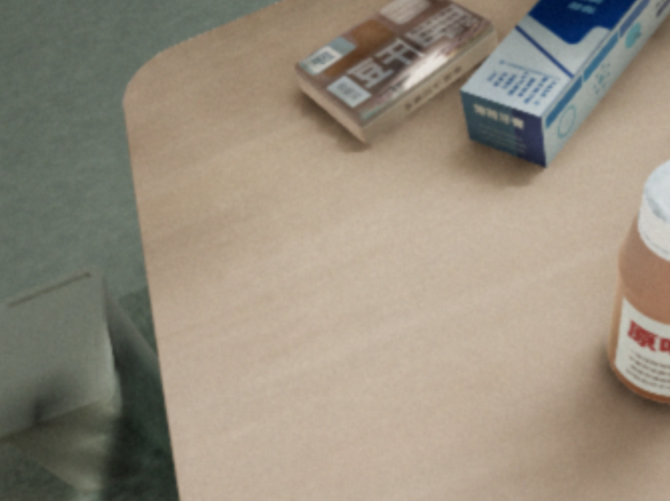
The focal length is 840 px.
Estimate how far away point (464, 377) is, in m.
0.43
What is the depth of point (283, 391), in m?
0.46
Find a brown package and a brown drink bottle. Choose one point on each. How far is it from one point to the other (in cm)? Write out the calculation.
Brown package: at (434, 49), depth ≈ 55.2 cm
Brown drink bottle: at (664, 333), depth ≈ 34.5 cm
Offset across the image ≈ 17.3 cm
Depth offset = 55.2 − 34.5 = 20.7 cm
Straight-line distance = √(offset across the image² + depth offset²) = √(17.3² + 20.7²) = 27.0 cm
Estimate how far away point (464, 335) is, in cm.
44.4
